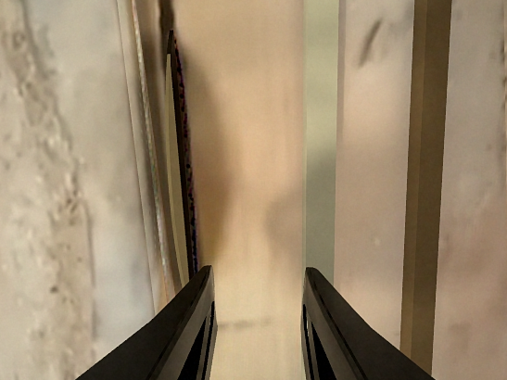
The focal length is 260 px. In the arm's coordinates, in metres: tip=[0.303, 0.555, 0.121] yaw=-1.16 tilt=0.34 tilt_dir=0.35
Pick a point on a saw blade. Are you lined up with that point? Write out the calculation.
Saw blade: pixel (186, 271)
Spot straight below the gripper: (255, 243)
Gap right in the picture ≈ -0.034 m
Gap up in the picture ≈ -0.009 m
Picture right, in the arm's axes = (cos(yaw), sin(yaw)) = (cos(-1.16), sin(-1.16)) = (0.399, -0.917)
Picture up, in the arm's axes = (-sin(yaw), cos(yaw)) = (0.917, 0.399)
Move = gap right × picture right + gap up × picture up = -0.034 × (0.399, -0.917) + (-0.009) × (0.917, 0.399) = (-0.022, 0.028) m
New position = tip + move = (0.303, 0.555) + (-0.022, 0.028) = (0.281, 0.583) m
Length of the move = √((-0.022)² + 0.028²) = 0.036 m
Lined up (within 0.02 m)? 0.036 ≥ 0.02, so no
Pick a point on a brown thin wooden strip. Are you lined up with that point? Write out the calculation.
Brown thin wooden strip: pixel (434, 29)
Spot straight below the gripper: (255, 243)
Gap right in the picture ≈ 0.081 m
Gap up in the picture ≈ 0.103 m
Picture right, in the arm's axes = (cos(yaw), sin(yaw)) = (cos(-1.16), sin(-1.16)) = (0.399, -0.917)
Picture up, in the arm's axes = (-sin(yaw), cos(yaw)) = (0.917, 0.399)
Move = gap right × picture right + gap up × picture up = 0.081 × (0.399, -0.917) + 0.103 × (0.917, 0.399) = (0.127, -0.033) m
New position = tip + move = (0.303, 0.555) + (0.127, -0.033) = (0.430, 0.522) m
Length of the move = √(0.127² + (-0.033)²) = 0.131 m
Lined up (within 0.02 m)? 0.131 ≥ 0.02, so no
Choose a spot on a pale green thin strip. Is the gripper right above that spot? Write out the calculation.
Pale green thin strip: pixel (316, 12)
Spot straight below the gripper: (255, 243)
Gap right in the picture ≈ 0.027 m
Gap up in the picture ≈ 0.110 m
Picture right, in the arm's axes = (cos(yaw), sin(yaw)) = (cos(-1.16), sin(-1.16)) = (0.399, -0.917)
Picture up, in the arm's axes = (-sin(yaw), cos(yaw)) = (0.917, 0.399)
Move = gap right × picture right + gap up × picture up = 0.027 × (0.399, -0.917) + 0.110 × (0.917, 0.399) = (0.112, 0.019) m
New position = tip + move = (0.303, 0.555) + (0.112, 0.019) = (0.415, 0.574) m
Length of the move = √(0.112² + 0.019²) = 0.114 m
Lined up (within 0.02 m)? 0.114 ≥ 0.02, so no
